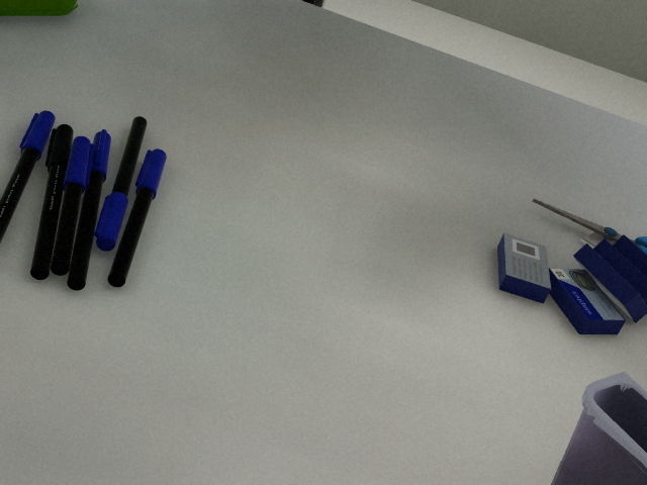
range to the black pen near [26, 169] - 578 millimetres
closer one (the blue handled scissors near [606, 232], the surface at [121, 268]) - the surface at [121, 268]
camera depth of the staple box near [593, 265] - 653 millimetres
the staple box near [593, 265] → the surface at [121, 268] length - 303 millimetres
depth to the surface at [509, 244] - 663 millimetres
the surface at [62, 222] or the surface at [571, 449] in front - the surface at [571, 449]
